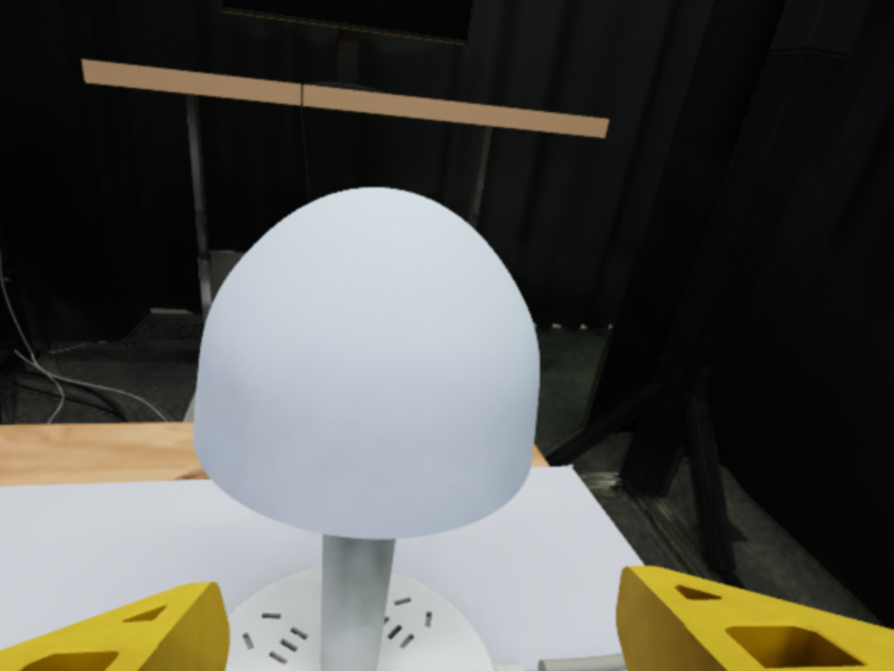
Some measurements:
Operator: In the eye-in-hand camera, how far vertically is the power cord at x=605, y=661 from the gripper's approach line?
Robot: Shift 131 mm down to line up.
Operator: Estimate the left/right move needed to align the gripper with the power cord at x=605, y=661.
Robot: Approximately 81 mm right.
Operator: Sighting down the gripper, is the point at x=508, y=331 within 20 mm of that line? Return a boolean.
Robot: False
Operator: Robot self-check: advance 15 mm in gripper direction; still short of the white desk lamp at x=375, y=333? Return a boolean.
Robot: True
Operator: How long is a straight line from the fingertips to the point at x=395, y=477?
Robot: The fingertips are 22 mm from the point at x=395, y=477.
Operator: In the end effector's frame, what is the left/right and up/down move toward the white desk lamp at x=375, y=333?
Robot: Just 8 mm left and 37 mm up.
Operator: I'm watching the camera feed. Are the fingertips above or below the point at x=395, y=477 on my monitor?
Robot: In the photo, the fingertips are below the point at x=395, y=477.
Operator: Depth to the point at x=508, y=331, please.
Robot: That's 113 mm.
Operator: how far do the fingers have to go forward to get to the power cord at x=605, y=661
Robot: Approximately 87 mm.
